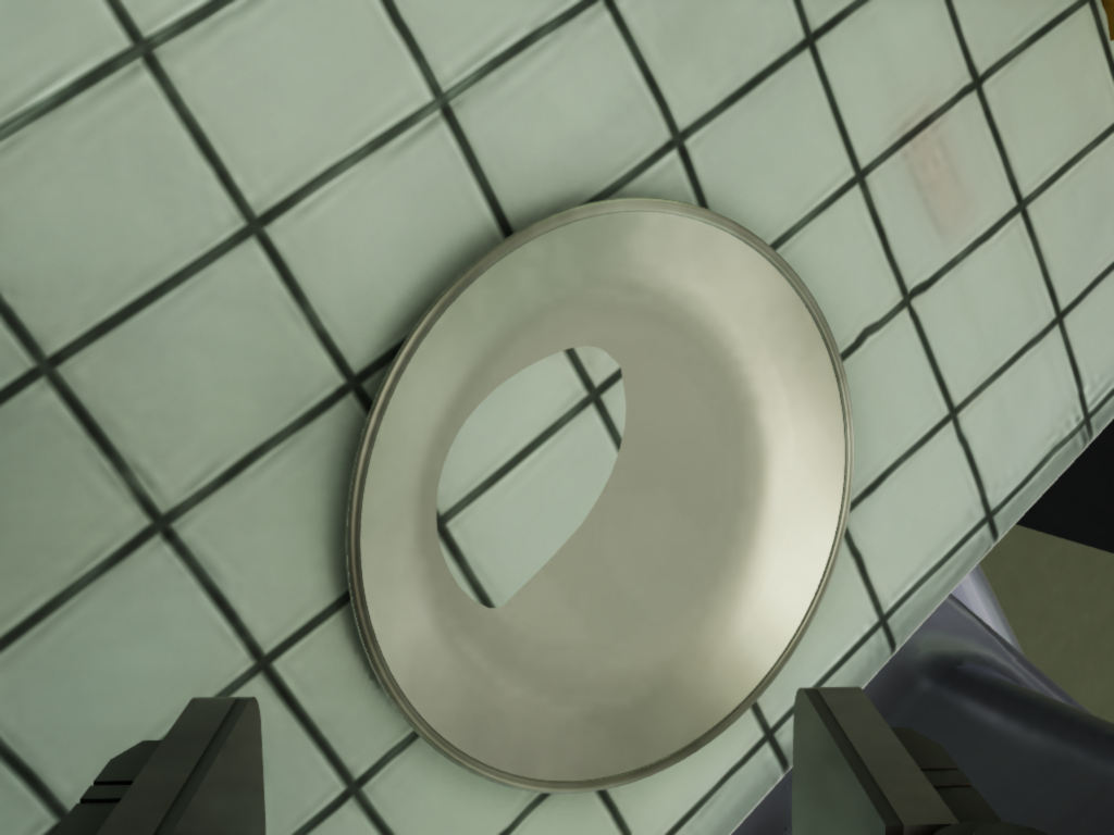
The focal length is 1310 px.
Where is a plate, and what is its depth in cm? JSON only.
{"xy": [760, 443], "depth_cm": 31.9}
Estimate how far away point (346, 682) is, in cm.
27.3
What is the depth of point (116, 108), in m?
0.23
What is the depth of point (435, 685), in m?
0.28
